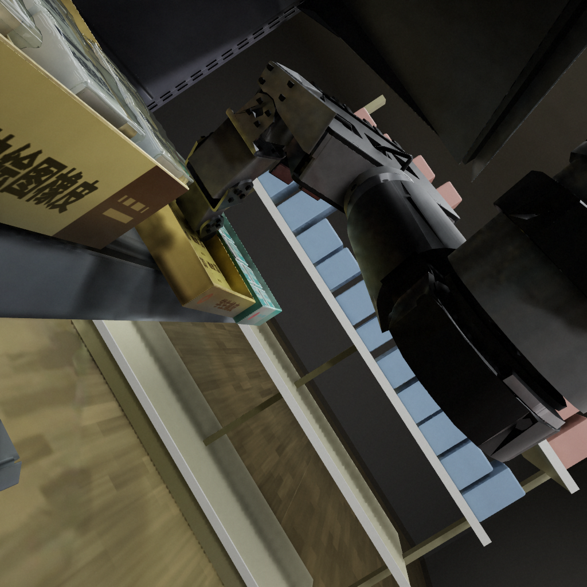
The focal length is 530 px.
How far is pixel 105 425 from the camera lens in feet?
6.707

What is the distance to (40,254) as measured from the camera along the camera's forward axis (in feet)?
0.656

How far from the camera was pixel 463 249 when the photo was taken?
0.583ft

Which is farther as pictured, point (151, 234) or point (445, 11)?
point (445, 11)

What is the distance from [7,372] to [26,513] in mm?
478

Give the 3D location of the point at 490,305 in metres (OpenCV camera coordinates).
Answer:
(0.059, 0.003, 0.157)

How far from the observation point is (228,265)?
42.6cm

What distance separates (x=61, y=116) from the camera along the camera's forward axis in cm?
13.4

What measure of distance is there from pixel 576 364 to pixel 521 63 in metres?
0.343

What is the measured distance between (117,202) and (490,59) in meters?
0.381

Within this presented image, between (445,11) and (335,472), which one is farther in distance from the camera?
(335,472)

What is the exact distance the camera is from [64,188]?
6.57 inches

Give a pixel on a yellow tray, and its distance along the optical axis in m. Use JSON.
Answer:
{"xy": [177, 276], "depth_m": 0.305}

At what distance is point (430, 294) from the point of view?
174 millimetres

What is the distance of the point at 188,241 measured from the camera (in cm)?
30.6

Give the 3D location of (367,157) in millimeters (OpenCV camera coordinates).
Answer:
(44, -80, 312)

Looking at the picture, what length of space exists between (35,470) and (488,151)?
152.3 cm

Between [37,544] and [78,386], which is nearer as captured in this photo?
[37,544]
